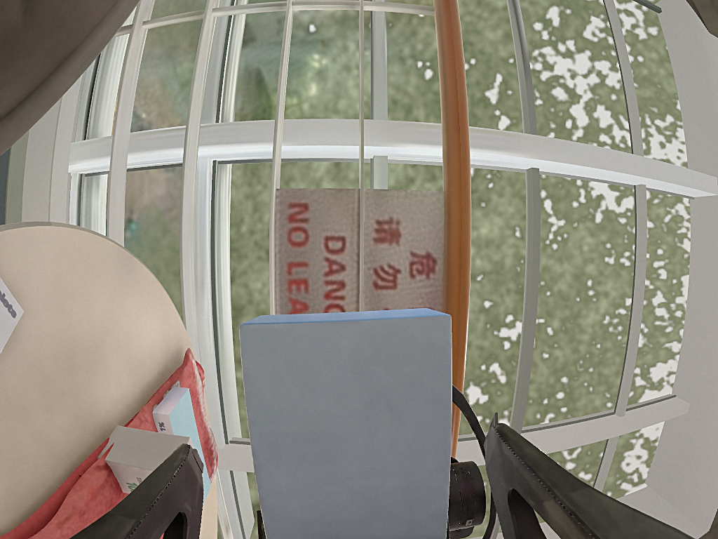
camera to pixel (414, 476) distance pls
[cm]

8

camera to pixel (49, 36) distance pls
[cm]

35

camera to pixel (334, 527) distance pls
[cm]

8

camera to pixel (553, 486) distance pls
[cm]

6

